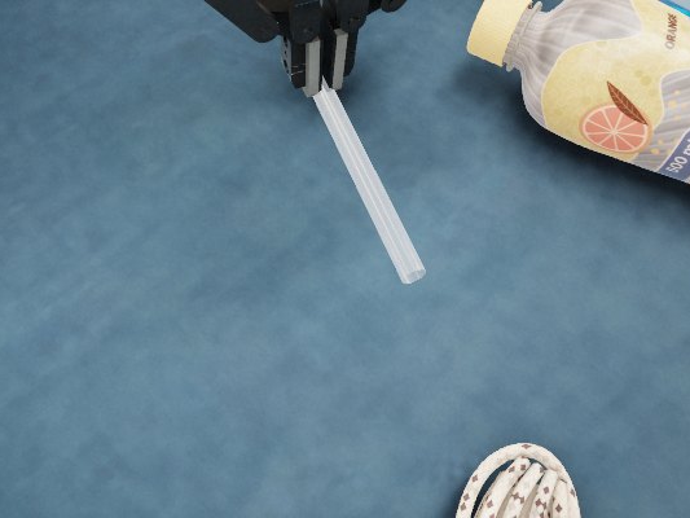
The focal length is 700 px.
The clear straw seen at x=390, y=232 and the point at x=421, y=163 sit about 5 centimeters from each other.
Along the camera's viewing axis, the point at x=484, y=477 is 24 centimeters out.
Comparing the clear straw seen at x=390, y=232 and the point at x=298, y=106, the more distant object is the point at x=298, y=106.
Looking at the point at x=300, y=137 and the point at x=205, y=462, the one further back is the point at x=300, y=137.
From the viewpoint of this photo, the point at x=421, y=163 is 33 centimeters away.
